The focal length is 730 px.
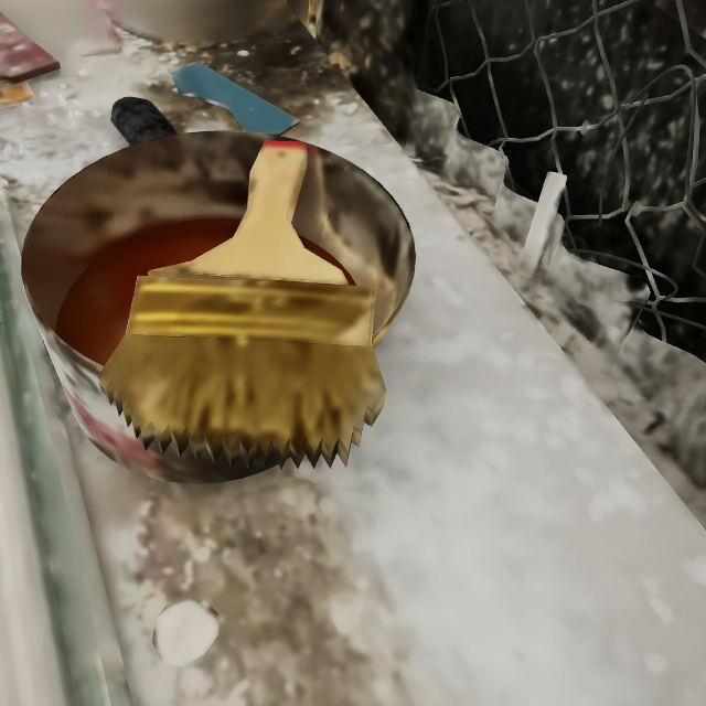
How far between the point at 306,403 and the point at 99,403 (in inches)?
3.65

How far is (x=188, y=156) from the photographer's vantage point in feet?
1.252

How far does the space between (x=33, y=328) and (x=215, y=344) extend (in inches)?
6.00

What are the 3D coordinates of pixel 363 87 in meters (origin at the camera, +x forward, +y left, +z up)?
(0.608, -0.009, 0.220)

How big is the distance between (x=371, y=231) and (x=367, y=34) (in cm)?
27.7

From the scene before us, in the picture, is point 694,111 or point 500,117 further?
point 500,117

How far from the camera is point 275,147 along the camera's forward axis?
35.8 centimetres

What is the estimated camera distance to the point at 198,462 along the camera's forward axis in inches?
12.46

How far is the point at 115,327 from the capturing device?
347 millimetres

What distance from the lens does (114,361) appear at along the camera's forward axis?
266 millimetres

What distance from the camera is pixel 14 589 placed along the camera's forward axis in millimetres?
283

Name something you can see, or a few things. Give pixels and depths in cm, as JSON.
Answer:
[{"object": "flat blue sheet", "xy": [192, 84], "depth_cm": 54.8}, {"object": "paint brush", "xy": [263, 357], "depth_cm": 27.1}, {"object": "orange sheet", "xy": [7, 95], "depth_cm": 51.7}, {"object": "mesh fence", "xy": [690, 185], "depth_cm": 41.5}]

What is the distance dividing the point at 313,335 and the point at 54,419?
0.468 ft

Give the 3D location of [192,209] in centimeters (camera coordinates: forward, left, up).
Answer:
(39.7, 8.7, 7.8)

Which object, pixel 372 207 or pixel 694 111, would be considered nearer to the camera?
pixel 372 207

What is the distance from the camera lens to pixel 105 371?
0.864 feet

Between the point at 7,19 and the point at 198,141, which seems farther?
the point at 7,19

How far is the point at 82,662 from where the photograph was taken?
26.6 centimetres
